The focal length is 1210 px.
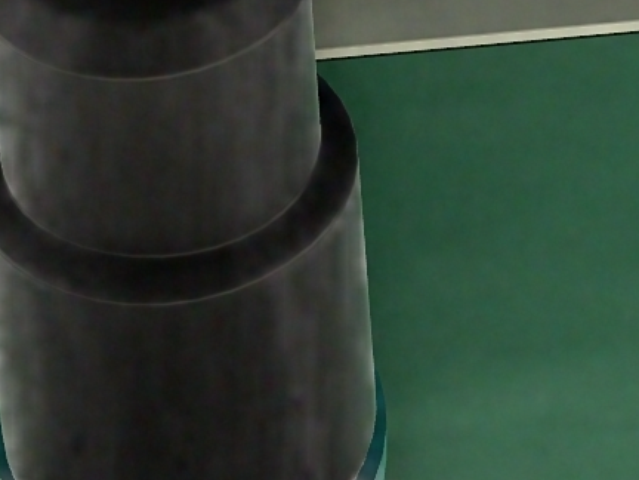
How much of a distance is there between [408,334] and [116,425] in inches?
2.18

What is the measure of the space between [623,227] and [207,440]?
5.4 centimetres

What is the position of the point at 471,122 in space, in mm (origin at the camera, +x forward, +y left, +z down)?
(112, -14, -11)

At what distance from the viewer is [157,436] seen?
0.088 metres

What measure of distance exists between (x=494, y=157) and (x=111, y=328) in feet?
0.159

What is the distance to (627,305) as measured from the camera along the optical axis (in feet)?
0.439

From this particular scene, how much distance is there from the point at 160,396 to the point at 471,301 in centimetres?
5.5

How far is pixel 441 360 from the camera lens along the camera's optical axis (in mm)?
142

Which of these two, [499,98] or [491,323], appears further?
[491,323]

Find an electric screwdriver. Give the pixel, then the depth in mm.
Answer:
[133,436], 89 mm

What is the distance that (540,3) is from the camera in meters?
0.106

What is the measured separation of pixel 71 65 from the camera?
2.72 inches

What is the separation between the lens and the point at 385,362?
142mm

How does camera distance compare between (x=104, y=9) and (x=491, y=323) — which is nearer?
(x=104, y=9)

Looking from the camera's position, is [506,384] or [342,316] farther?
[506,384]

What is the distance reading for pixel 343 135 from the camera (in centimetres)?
8.8

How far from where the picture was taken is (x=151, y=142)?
0.072 metres

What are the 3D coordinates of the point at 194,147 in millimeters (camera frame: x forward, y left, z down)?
(73, 8, -6)
